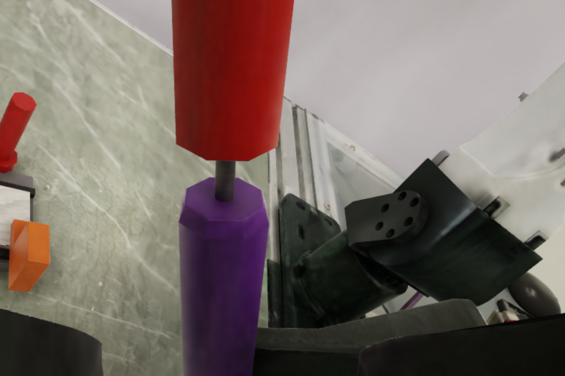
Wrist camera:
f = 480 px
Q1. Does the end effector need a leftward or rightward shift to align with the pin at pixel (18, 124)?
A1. Left

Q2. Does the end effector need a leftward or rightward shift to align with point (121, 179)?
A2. Left

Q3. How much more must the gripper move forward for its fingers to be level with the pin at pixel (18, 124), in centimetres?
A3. 17.7 centimetres

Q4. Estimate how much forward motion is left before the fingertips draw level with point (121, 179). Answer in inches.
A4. 10.0 inches

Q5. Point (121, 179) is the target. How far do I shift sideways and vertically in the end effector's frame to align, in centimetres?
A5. Left by 7.2 centimetres and down by 6.0 centimetres

